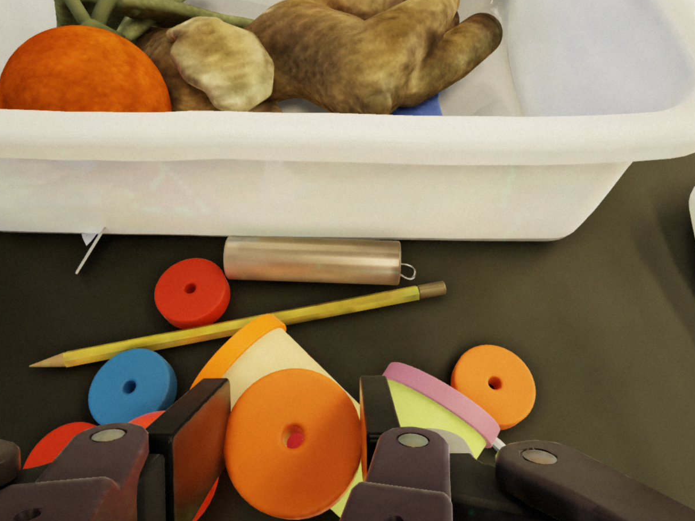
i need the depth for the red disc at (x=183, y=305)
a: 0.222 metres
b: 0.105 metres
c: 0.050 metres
a: 0.222 metres
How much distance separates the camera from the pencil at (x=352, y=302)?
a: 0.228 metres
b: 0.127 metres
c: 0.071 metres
a: 0.228 metres
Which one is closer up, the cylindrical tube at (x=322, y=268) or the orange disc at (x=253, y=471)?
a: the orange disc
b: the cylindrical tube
a: the orange disc
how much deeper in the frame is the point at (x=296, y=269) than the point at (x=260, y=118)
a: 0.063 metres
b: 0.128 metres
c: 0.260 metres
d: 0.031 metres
a: 0.063 metres
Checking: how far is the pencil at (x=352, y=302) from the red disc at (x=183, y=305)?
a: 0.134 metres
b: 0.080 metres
b: 0.080 metres
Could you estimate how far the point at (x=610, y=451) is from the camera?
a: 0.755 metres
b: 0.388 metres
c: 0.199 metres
c: 0.199 metres
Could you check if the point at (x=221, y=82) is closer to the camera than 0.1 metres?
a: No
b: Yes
a: No
